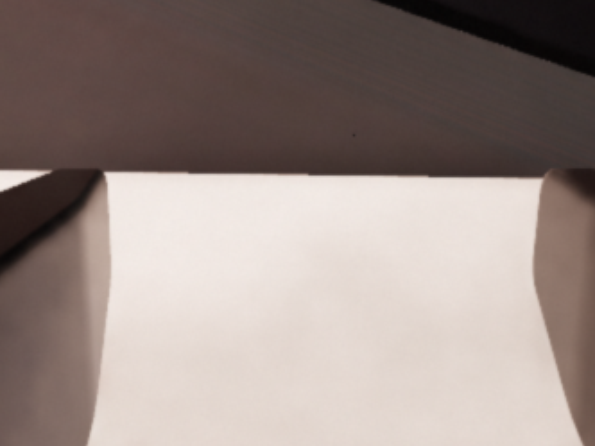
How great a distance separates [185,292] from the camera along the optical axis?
0.483 ft

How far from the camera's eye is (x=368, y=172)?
0.17m

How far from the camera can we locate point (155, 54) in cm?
17.3

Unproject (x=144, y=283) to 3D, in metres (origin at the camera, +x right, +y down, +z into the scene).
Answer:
(-0.020, 0.008, 0.148)

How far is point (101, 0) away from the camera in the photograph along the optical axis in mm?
178

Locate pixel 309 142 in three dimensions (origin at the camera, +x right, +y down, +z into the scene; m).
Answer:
(0.002, -0.012, 0.167)

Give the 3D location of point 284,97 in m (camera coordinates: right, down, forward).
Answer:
(-0.002, -0.019, 0.171)

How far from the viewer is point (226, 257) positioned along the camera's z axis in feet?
0.49

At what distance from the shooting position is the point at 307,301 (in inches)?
5.80

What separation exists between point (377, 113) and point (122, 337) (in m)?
0.05

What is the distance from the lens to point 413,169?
16.5cm

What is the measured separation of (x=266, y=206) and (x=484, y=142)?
0.04 m

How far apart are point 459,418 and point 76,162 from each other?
66 mm

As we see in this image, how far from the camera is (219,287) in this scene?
148 mm

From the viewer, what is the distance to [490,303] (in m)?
0.15

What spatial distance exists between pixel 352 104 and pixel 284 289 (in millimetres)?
36
